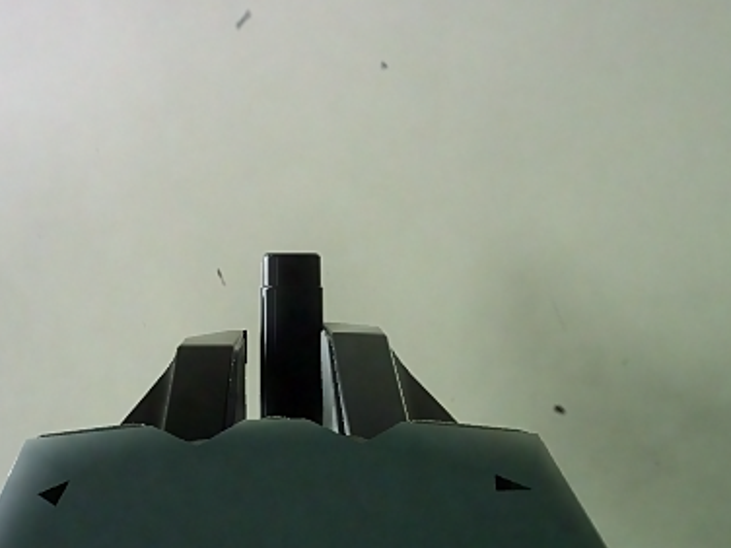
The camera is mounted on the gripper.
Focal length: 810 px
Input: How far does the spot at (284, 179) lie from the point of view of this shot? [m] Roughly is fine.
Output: Depth: 0.17 m.
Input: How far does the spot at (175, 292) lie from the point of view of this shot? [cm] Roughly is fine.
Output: About 22 cm from the camera.
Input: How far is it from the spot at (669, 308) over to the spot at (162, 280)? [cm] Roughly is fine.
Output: They're about 14 cm apart.
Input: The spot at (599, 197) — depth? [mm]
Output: It's 120 mm away.
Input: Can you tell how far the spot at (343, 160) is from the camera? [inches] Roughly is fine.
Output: The camera is 6 in from the spot at (343, 160).
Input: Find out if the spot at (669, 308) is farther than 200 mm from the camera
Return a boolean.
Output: False
